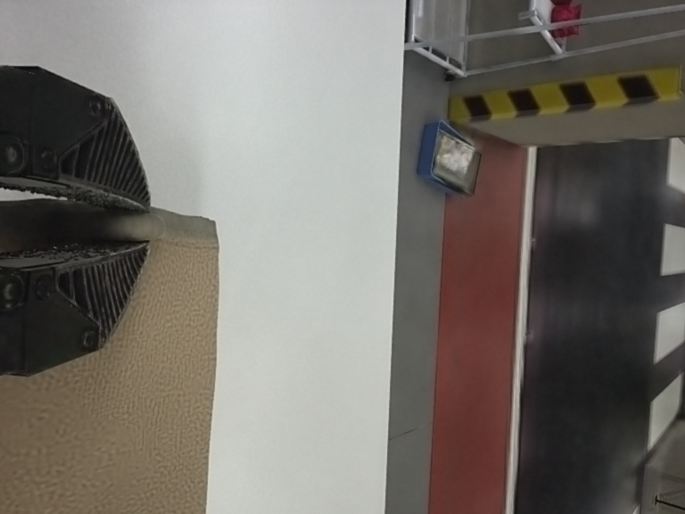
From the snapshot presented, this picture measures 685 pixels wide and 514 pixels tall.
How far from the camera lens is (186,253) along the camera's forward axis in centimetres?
23.8

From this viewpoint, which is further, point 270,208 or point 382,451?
point 382,451

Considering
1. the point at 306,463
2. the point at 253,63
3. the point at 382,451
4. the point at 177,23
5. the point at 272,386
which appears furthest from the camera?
the point at 382,451

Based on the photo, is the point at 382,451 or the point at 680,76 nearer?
the point at 382,451

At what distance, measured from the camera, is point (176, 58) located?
1.199 ft

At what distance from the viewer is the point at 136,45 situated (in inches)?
13.55

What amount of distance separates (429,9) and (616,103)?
70.9 centimetres

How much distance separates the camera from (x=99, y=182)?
15.4 centimetres

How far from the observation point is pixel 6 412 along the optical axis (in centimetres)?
18.7

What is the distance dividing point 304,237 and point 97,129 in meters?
0.32

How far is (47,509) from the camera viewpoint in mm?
199

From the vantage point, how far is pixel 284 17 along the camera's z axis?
1.427 ft

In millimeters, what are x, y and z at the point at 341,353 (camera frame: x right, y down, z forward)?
(-1, 90, 517)

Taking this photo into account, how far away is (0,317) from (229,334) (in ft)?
0.99

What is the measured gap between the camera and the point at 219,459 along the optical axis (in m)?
0.42

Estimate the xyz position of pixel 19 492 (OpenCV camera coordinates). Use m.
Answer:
(-0.112, 0.082, 0.192)

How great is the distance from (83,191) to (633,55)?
201.8 centimetres
